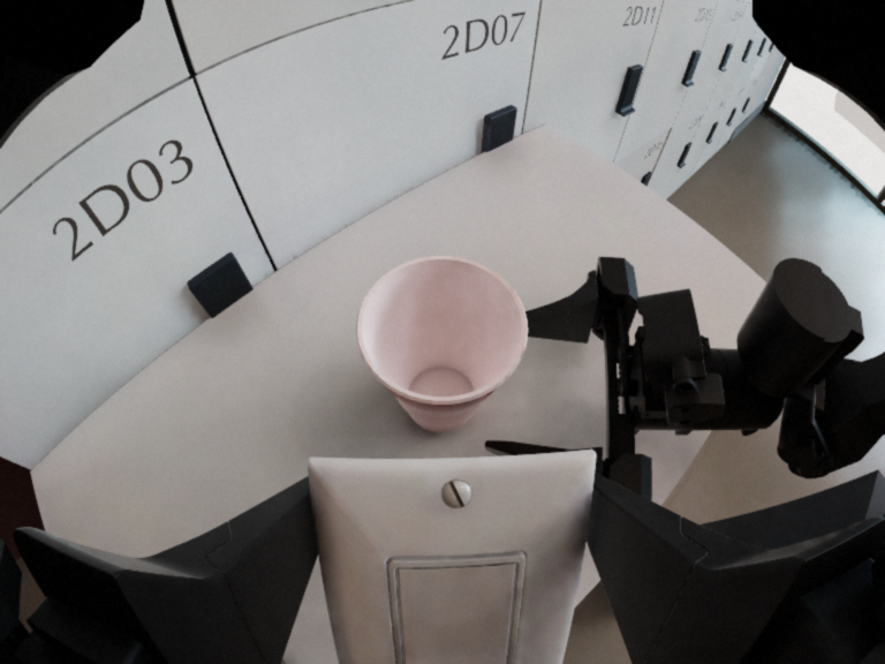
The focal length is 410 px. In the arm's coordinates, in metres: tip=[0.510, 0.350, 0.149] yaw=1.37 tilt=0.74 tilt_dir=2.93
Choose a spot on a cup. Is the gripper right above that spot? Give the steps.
Cup: pixel (476, 322)
Spot straight below the gripper: (442, 528)
Error right in the picture ≈ 0.023 m
Error up in the picture ≈ 0.130 m
Picture right, in the arm's axes = (cos(yaw), sin(yaw)) = (cos(1.37), sin(1.37)) = (0.199, 0.980)
Picture up, in the arm's axes = (-sin(yaw), cos(yaw)) = (-0.980, 0.199)
Move = error right * picture right + error up * picture up = 0.023 * (0.199, 0.980) + 0.130 * (-0.980, 0.199) = (-0.123, 0.048) m
Target = tip + move = (0.510, 0.350) + (-0.123, 0.048) = (0.387, 0.398) m
Distance to move = sqrt((-0.123)^2 + 0.048^2) = 0.132 m
Lined up (within 0.02 m)? 0.132 >= 0.02, so no
